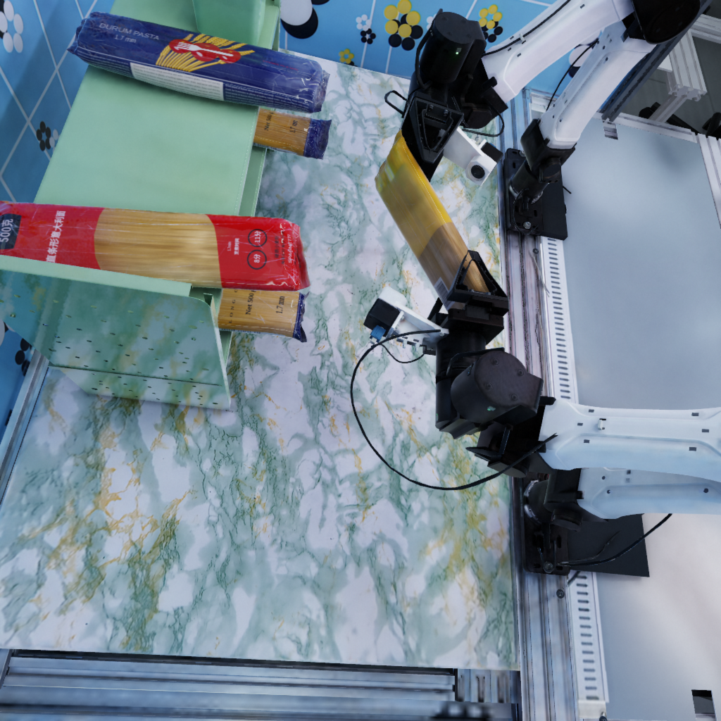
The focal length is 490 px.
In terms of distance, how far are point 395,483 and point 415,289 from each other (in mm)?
341

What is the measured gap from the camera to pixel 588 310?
919 millimetres

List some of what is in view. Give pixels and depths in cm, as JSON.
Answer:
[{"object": "yellow pasta bag", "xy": [415, 220], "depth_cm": 61.6}, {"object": "green shelf", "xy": [169, 346], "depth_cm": 49.3}, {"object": "blue pasta bag", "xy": [194, 59], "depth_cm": 53.6}]

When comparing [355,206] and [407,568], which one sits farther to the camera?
[355,206]

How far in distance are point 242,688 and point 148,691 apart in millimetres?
120

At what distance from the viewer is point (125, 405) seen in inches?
27.33

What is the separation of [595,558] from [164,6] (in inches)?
37.89

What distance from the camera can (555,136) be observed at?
80.4 cm

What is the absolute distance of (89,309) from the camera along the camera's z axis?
423 millimetres

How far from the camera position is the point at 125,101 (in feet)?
1.794

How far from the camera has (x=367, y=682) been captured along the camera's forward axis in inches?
25.64

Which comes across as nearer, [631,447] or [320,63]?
[631,447]

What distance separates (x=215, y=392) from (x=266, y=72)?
0.388 meters

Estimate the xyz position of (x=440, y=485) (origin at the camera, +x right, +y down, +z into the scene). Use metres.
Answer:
(0.122, 0.191, 0.743)

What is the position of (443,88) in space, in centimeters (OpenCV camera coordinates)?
(11.7, -38.4, 68.4)

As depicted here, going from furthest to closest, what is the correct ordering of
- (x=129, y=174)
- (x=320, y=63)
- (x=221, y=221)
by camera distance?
1. (x=320, y=63)
2. (x=129, y=174)
3. (x=221, y=221)

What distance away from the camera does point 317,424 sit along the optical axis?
739mm

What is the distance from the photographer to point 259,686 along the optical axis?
0.618 metres
